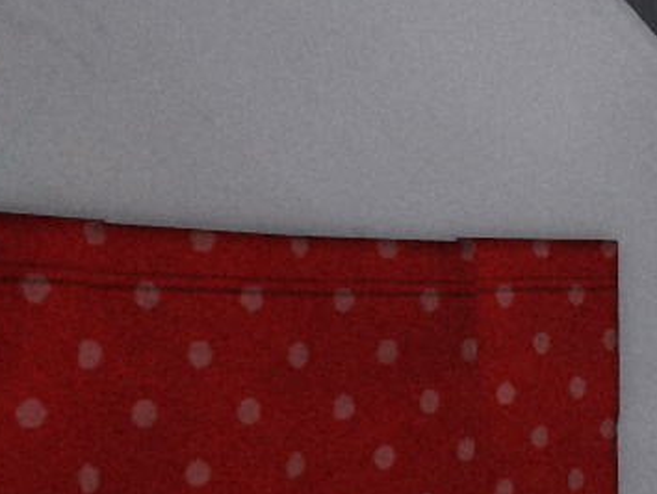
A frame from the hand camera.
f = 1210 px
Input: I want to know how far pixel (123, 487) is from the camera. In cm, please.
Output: 35.9 centimetres.
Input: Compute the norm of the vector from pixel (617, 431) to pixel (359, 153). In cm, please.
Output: 15.7 centimetres.
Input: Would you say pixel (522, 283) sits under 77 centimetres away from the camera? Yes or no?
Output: Yes.
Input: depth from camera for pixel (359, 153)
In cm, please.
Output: 41.5 centimetres.
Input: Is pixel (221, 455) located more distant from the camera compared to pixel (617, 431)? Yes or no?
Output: No.
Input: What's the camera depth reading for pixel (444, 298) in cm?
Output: 42.6 centimetres.
